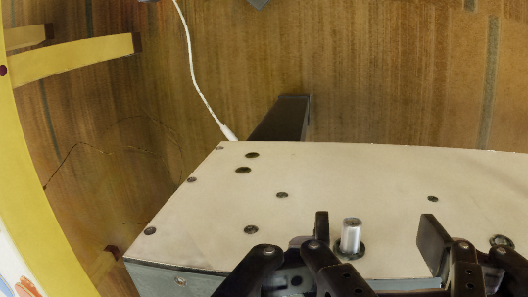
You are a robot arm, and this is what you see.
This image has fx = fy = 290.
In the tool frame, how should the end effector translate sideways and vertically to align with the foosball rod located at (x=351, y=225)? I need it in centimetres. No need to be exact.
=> 1 cm left / 2 cm down.
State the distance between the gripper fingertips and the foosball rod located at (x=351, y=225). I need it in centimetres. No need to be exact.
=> 5 cm.
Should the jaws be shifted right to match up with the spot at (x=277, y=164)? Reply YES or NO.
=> NO.
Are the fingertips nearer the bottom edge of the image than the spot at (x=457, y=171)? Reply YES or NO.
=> YES.
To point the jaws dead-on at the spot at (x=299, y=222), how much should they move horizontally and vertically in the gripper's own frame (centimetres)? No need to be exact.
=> 5 cm left / 4 cm down.
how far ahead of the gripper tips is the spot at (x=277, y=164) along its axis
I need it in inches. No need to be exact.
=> 9 in.
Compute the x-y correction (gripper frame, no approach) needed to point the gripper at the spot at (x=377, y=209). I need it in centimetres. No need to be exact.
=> 3 cm right / 4 cm down.
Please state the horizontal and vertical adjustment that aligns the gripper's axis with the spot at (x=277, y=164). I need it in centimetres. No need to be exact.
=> 9 cm left / 2 cm down.
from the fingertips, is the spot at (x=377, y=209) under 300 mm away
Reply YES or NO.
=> YES.
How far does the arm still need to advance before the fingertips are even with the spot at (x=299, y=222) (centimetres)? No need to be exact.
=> 9 cm.
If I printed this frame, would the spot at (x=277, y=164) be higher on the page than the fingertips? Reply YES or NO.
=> YES.
